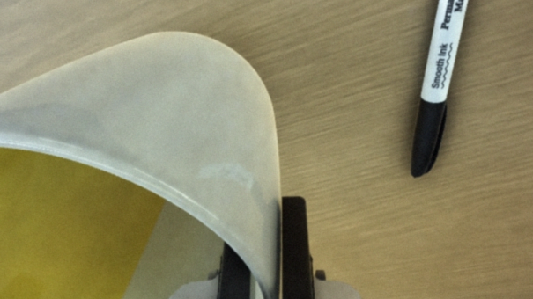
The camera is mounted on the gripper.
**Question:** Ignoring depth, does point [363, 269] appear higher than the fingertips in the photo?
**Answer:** no

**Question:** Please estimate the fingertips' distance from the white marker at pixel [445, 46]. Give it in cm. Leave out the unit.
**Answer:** 11.6

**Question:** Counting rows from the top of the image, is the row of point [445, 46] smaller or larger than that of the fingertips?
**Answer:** smaller

